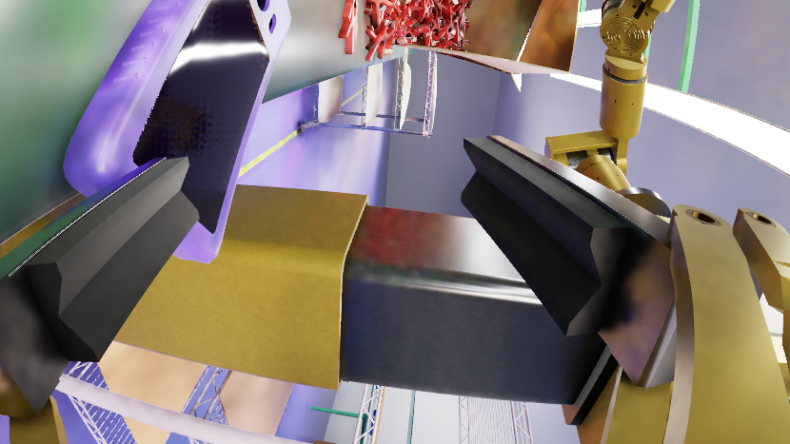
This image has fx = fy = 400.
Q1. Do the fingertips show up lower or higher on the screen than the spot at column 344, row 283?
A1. Higher.

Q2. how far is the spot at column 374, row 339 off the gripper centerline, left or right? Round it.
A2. Right: 4 cm.

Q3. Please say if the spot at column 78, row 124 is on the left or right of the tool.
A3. Left.

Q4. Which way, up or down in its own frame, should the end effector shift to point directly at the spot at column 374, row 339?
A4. Down.

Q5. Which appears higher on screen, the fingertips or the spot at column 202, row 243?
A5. The fingertips.

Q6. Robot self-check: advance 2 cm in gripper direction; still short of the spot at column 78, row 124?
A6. No.

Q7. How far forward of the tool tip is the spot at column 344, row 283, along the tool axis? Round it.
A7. About 16 cm.

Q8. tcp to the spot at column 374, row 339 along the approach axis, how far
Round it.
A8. About 15 cm.

